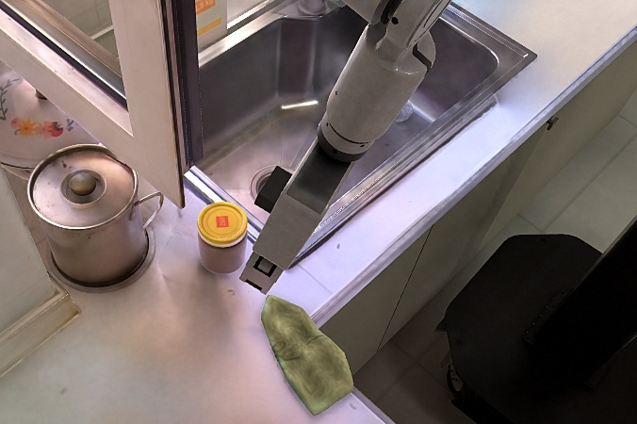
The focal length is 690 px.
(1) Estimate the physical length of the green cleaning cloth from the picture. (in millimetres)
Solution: approx. 172 mm
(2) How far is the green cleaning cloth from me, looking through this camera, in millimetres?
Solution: approx. 882 mm
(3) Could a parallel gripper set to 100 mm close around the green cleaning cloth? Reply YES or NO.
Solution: YES
